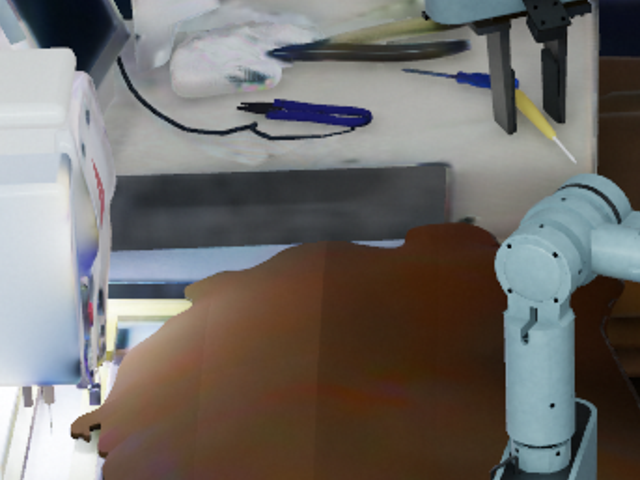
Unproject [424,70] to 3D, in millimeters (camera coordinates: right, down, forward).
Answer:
(81, -132, 4461)

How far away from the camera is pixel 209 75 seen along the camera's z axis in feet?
14.538

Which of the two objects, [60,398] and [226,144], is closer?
[60,398]

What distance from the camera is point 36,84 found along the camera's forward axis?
3.778 m

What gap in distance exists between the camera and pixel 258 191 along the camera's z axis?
4278mm

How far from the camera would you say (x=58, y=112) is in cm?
375.0

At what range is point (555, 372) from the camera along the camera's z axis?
348.0 cm

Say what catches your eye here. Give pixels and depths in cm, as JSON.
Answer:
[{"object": "crumpled white cloth", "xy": [213, 71], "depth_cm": 443.2}]

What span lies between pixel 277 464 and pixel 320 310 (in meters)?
0.193

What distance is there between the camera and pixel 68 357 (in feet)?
12.329

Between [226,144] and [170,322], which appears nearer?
[170,322]

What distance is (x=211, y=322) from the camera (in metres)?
4.008

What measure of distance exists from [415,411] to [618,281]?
1.013 ft

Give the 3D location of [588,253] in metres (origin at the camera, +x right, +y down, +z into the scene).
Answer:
(0.162, 0.008, 3.470)

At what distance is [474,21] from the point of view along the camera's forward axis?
14.139 ft

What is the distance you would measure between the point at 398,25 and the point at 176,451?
733mm

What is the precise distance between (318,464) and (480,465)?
0.109m

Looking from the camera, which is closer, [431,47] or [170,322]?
[170,322]
